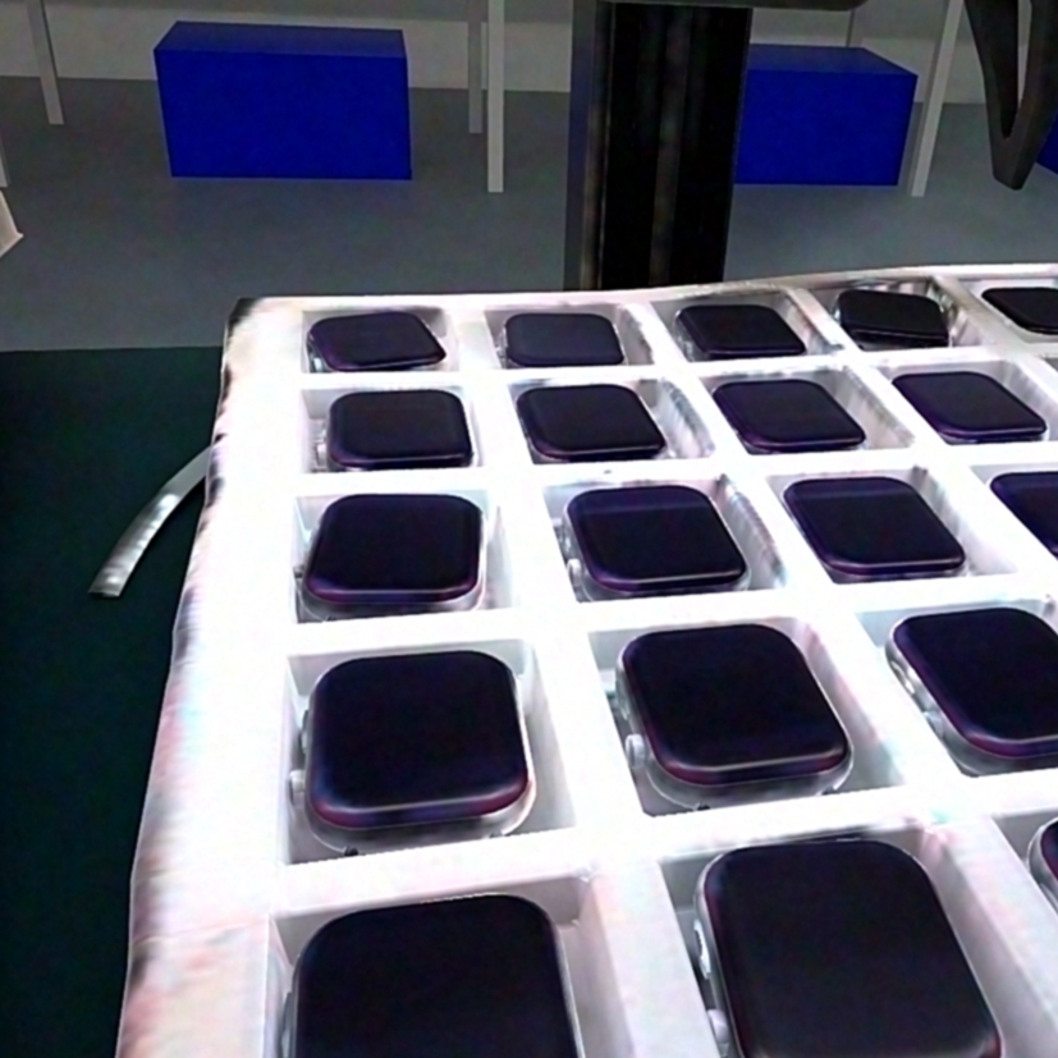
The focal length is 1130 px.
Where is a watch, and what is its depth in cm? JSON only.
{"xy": [723, 729], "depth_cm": 20.1}
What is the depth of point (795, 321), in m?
0.383
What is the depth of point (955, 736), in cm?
20.8
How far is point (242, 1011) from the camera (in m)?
0.149
